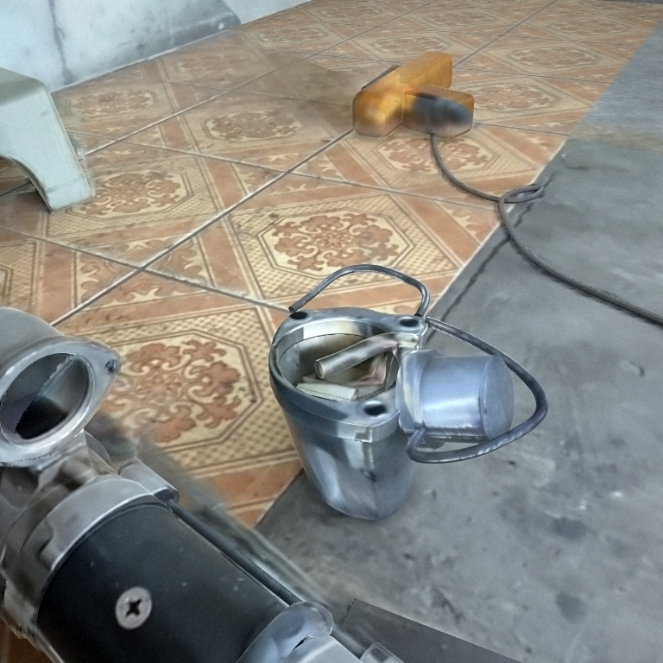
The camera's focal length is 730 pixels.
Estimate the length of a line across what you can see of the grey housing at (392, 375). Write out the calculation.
Physical size ≈ 13.3 cm
Opposite edges: (291, 436), (466, 331)
Apparent size = √((466 − 291)² + (436 − 331)²) = 204 px
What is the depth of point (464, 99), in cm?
104.7
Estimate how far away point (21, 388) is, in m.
0.364
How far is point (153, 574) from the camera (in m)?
0.324
